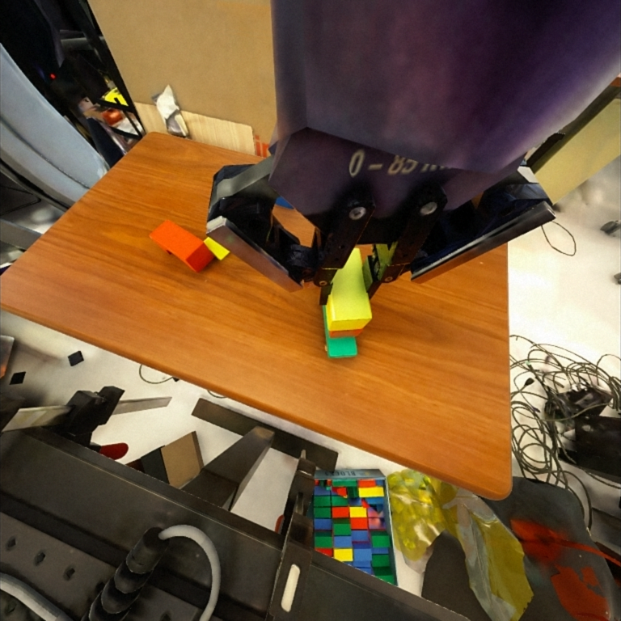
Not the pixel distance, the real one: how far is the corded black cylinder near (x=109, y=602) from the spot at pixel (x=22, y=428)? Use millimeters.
169 mm

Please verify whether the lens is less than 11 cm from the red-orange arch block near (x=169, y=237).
No

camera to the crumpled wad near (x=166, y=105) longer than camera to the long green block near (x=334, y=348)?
Yes

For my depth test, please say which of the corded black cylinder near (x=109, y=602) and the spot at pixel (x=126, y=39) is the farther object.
The spot at pixel (x=126, y=39)

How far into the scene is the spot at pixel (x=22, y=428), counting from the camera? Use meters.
0.181 m

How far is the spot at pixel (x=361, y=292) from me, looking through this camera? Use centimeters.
14.7 cm

